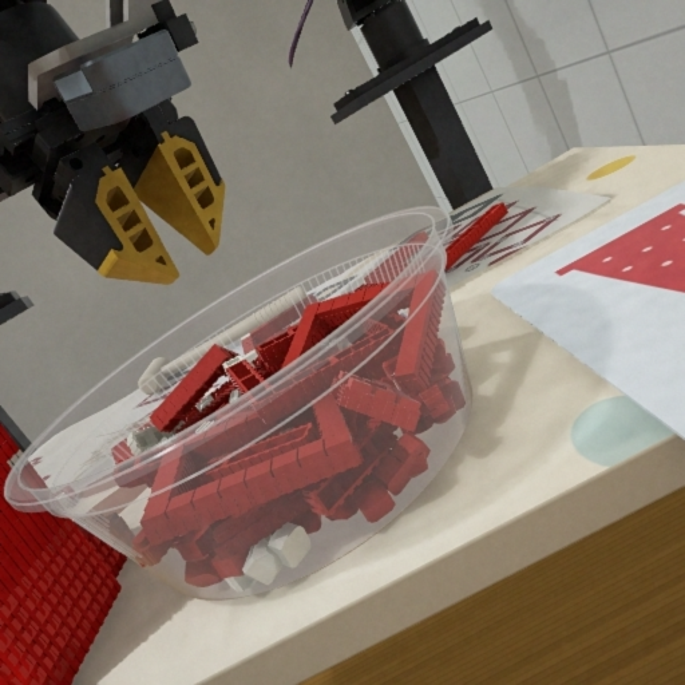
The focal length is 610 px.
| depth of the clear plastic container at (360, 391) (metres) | 0.15 |
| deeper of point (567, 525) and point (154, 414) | point (154, 414) |
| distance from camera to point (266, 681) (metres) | 0.16 |
